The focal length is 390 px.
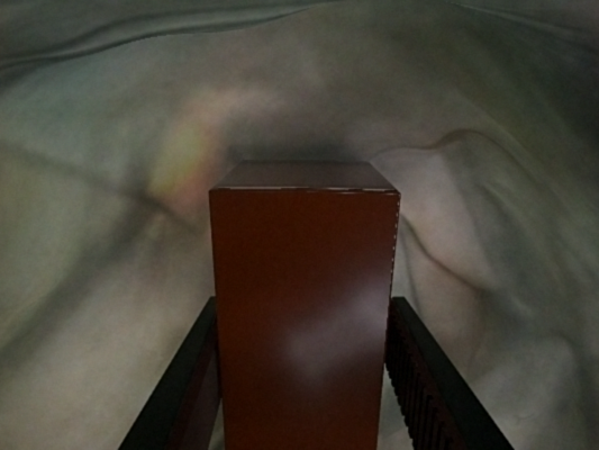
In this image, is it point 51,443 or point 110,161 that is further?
point 51,443

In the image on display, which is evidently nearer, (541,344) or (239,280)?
(239,280)

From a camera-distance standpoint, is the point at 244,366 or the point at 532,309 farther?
the point at 532,309

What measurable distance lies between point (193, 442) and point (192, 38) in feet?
0.332

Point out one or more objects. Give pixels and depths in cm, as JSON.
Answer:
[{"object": "long brown box", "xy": [311, 309], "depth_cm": 10.5}]

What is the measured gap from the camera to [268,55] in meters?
0.123

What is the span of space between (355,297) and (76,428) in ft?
0.468

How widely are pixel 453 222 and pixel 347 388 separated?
83 mm

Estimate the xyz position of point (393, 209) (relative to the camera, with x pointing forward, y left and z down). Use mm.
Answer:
(97, -23, -4)

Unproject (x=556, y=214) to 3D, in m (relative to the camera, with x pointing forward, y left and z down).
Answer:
(0.118, -0.076, -0.003)

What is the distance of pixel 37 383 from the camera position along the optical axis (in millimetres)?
149

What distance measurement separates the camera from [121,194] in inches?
4.88

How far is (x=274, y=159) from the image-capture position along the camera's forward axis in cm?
14.8

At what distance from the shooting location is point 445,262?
168 mm

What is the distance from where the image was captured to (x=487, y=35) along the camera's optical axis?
0.090m

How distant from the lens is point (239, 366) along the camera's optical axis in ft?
0.365

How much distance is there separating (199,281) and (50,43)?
11.1 cm

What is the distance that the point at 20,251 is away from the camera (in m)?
0.100
